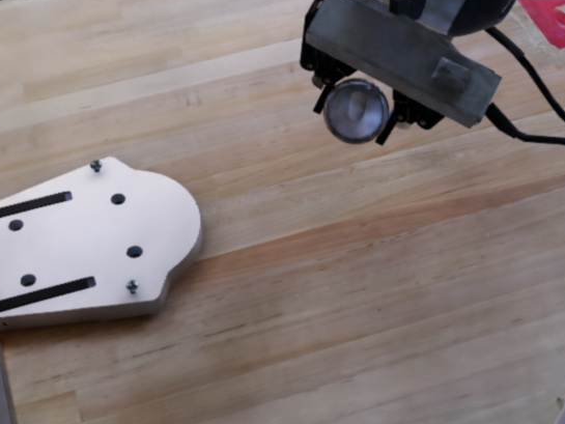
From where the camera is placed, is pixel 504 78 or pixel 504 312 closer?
pixel 504 312

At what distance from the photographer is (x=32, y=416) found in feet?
3.224

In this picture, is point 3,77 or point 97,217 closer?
point 97,217

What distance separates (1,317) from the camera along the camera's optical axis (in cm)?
102.7

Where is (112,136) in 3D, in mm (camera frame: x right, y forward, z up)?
(-177, 1199, 79)

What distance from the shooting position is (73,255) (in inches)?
42.13

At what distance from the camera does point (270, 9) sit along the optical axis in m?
1.323

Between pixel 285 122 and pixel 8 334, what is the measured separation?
36.3 cm

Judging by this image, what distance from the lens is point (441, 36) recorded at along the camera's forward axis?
785mm

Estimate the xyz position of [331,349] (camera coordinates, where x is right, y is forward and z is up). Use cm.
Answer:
(4.3, 101.7, -12.2)

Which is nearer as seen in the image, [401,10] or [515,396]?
[401,10]

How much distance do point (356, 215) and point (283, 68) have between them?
0.224 metres

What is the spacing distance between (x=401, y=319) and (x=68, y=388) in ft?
0.989

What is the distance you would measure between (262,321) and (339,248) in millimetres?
111

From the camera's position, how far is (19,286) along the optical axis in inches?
41.27

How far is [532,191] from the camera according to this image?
113.0 cm

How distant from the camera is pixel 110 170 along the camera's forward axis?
3.736 feet
